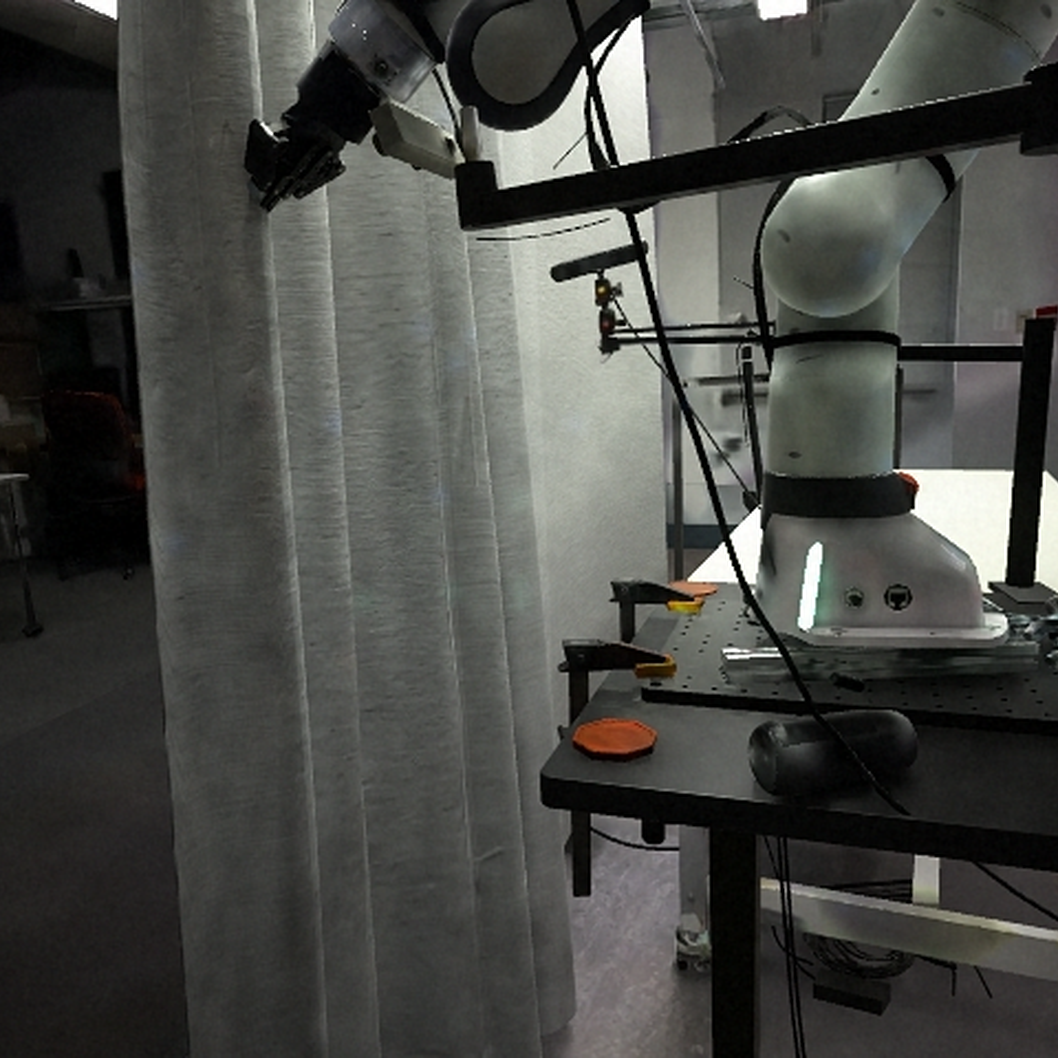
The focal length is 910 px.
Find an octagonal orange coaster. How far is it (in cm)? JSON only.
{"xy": [605, 737], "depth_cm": 71.1}
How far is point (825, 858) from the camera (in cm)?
208.0
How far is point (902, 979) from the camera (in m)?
1.674
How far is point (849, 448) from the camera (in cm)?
78.4
